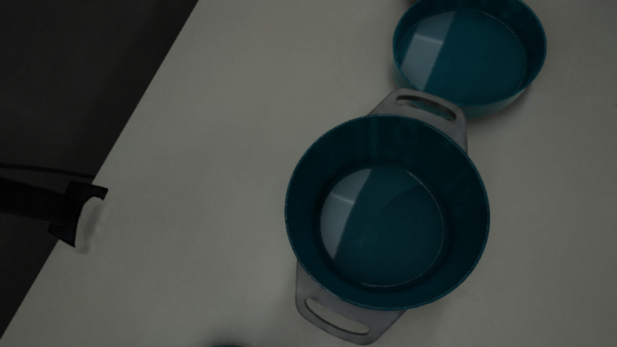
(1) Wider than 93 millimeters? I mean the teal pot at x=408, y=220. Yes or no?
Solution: yes
